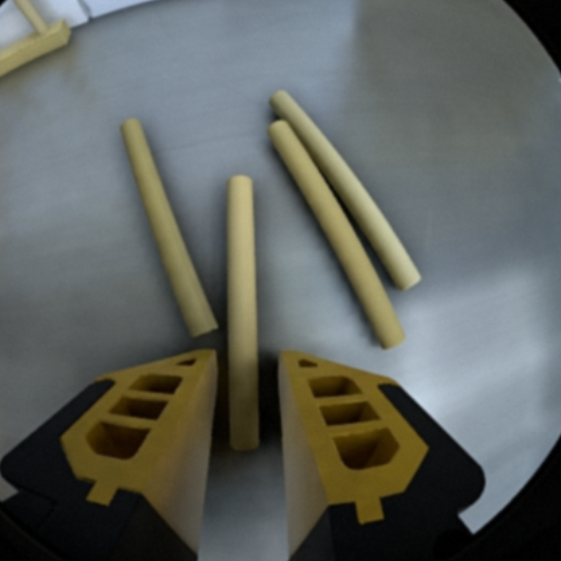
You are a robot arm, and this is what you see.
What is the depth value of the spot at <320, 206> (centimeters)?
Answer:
10.1 centimeters
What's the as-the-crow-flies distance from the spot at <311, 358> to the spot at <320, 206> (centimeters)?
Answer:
5.0 centimeters
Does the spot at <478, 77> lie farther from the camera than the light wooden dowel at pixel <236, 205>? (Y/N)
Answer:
Y
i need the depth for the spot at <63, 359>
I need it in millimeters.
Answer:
92 millimeters
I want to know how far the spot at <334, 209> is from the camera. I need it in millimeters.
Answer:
100 millimeters
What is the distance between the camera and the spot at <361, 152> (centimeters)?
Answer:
11.5 centimeters
